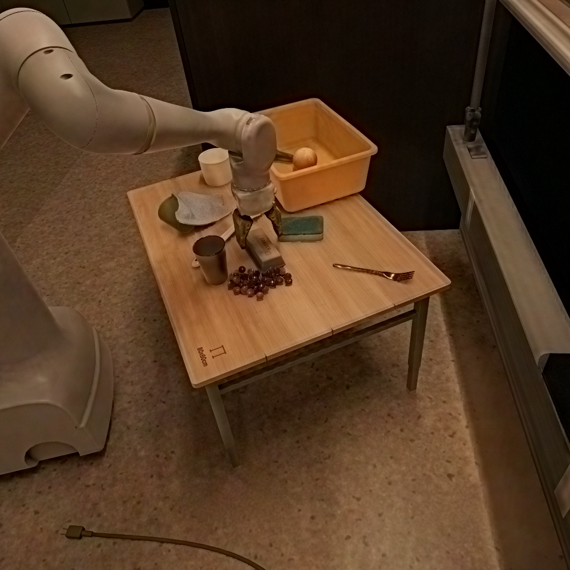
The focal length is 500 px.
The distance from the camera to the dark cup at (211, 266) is 43.4in.
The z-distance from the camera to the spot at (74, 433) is 49.5in.
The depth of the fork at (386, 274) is 43.8in.
